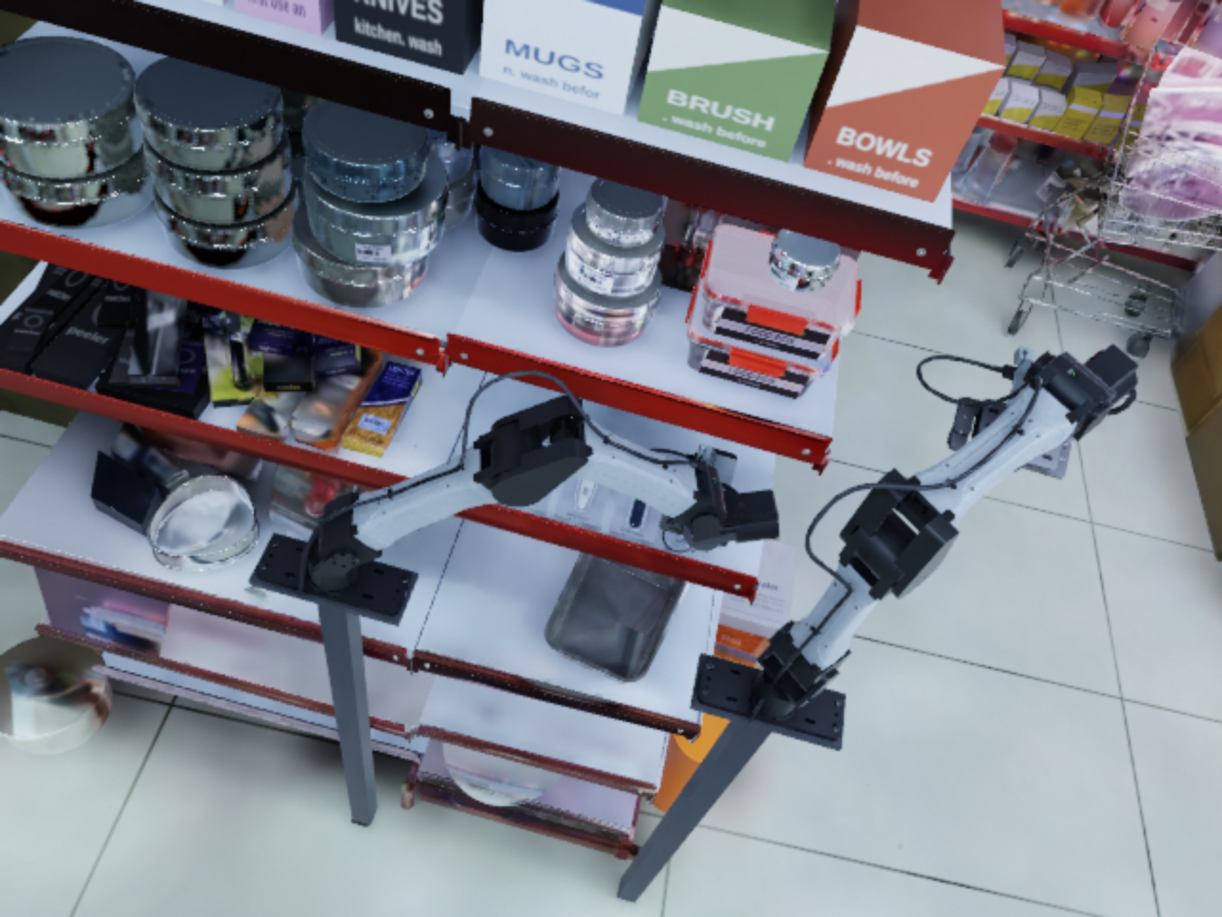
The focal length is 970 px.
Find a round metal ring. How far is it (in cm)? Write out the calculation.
Pixel: (201, 505)
Opposite edges: (149, 546), (253, 504)
Size in the image = sqrt((253 - 149)**2 + (546 - 504)**2) = 112 px
True size ~ 18.4 cm
Distance from the camera = focal length * true size / size in the image = 970 * 18.4 / 112 = 159.4 cm
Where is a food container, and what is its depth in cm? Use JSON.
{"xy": [760, 358], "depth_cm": 117.1}
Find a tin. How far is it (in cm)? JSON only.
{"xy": [25, 193], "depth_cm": 115.7}
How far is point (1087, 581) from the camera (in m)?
2.93
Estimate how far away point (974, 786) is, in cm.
247.9
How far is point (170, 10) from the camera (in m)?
0.92
